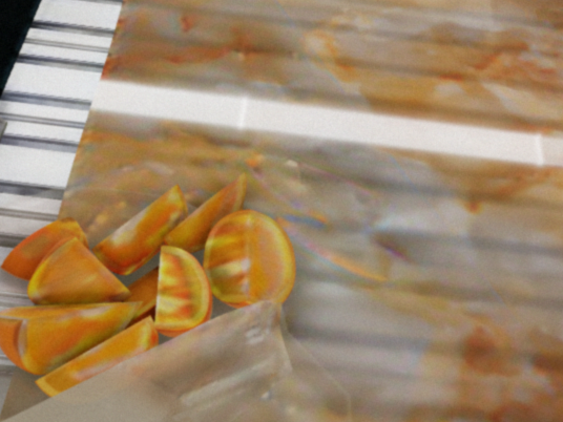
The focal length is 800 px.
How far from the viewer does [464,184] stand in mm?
548

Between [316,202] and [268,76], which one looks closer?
[316,202]

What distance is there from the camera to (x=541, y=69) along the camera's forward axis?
0.630 meters

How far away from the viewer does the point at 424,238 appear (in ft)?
1.692

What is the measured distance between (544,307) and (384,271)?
10.0 cm

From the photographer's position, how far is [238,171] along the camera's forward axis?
1.769ft

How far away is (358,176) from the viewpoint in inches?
21.44

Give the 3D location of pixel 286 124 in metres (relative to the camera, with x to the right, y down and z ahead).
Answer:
(0.003, -0.062, 0.570)

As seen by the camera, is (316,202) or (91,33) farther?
(91,33)

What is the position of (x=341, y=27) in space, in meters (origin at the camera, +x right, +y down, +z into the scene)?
(0.049, -0.147, 0.643)

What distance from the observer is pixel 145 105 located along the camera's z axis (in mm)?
571

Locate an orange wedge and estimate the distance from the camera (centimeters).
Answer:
(182, 302), 43.7 centimeters

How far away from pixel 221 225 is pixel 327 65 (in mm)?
194

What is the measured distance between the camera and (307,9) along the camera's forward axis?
654 millimetres

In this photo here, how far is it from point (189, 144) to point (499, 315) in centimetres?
23.3

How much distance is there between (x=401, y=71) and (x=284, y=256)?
223 millimetres

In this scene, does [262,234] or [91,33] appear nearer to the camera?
[262,234]

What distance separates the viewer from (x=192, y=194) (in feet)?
1.718
